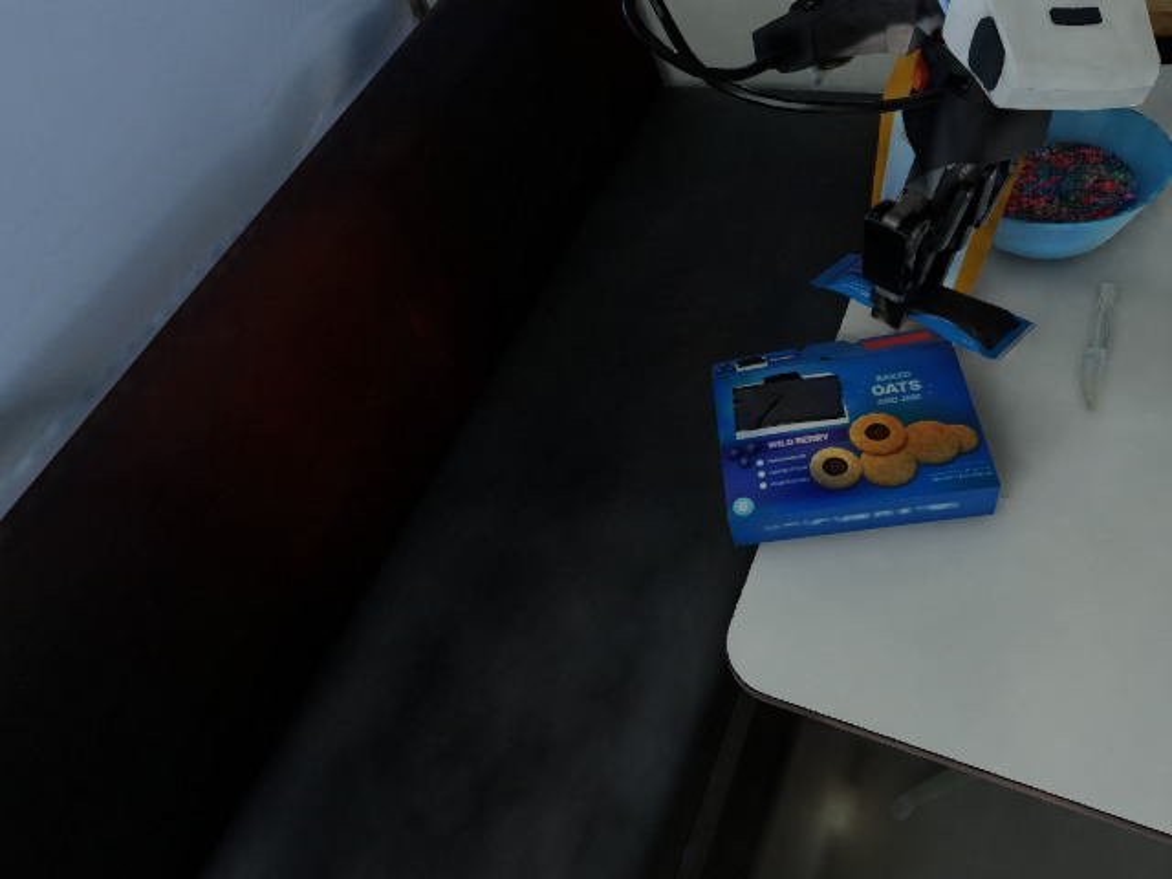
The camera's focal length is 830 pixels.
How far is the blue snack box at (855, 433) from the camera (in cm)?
62.7
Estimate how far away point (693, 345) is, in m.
1.145
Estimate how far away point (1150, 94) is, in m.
0.840
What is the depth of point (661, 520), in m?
0.999
